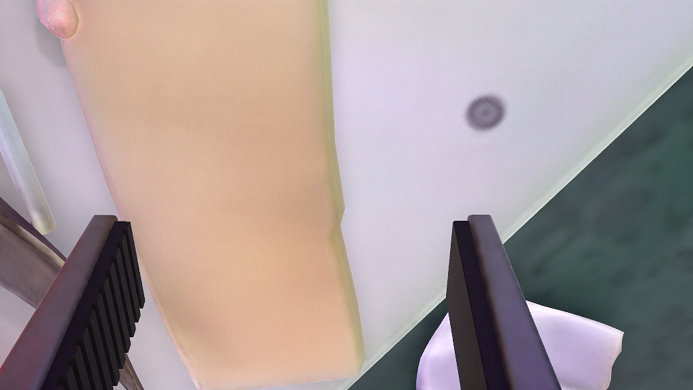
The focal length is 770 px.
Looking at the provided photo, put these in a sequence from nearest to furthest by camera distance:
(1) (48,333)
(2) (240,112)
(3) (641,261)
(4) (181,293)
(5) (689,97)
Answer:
(1) (48,333)
(2) (240,112)
(4) (181,293)
(5) (689,97)
(3) (641,261)

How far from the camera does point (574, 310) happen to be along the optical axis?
272mm

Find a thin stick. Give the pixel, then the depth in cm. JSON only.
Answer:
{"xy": [37, 209], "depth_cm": 17.9}

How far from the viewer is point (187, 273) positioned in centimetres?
18.9

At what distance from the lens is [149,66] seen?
0.16 m

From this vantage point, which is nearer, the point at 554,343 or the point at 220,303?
the point at 220,303

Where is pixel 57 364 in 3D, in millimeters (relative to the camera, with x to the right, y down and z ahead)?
(-44, 26, 116)

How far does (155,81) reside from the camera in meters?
0.16

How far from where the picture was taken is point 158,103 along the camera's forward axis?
0.536 ft

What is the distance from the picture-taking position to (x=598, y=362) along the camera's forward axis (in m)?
0.27

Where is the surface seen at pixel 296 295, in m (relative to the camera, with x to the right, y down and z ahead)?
(-0.013, 0.025, 0.193)

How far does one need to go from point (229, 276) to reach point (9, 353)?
0.249ft

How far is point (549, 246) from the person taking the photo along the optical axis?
25.6cm

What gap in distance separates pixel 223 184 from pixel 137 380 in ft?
0.21

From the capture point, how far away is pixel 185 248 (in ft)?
0.60

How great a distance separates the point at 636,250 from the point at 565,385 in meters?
0.05

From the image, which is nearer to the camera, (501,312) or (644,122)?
(501,312)

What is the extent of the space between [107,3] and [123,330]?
64 mm
